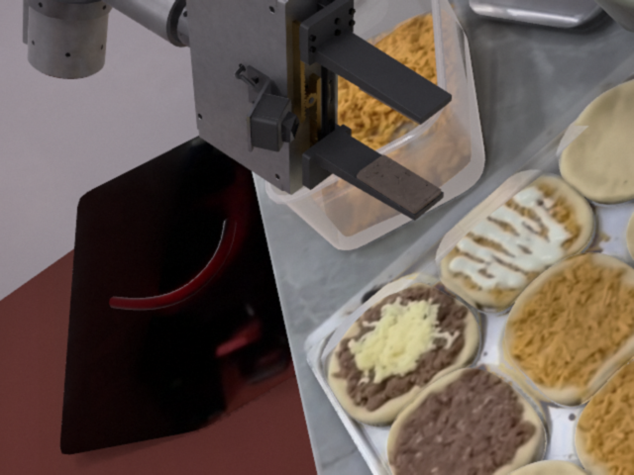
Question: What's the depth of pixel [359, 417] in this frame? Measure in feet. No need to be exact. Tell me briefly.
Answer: I'd say 3ft.

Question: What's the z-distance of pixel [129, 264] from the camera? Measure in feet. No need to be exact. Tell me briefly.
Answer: Maybe 8ft.

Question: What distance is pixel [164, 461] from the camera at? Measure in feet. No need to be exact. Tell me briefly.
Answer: It's 8ft away.

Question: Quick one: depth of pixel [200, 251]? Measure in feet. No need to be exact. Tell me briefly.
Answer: Depth: 8ft.

